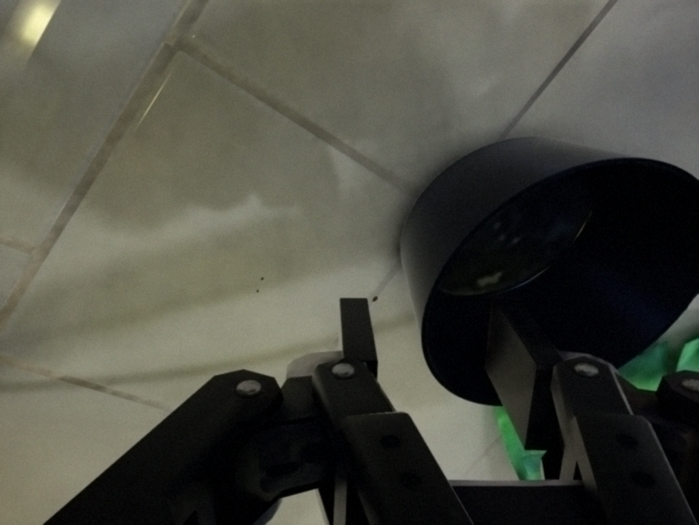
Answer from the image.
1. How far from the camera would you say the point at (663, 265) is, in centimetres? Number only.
22.5
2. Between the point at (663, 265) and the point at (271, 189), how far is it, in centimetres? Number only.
13.6
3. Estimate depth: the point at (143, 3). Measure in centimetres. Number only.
16.2
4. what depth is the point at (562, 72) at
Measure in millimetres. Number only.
211
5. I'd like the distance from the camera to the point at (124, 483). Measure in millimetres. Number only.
93
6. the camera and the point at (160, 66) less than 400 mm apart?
yes
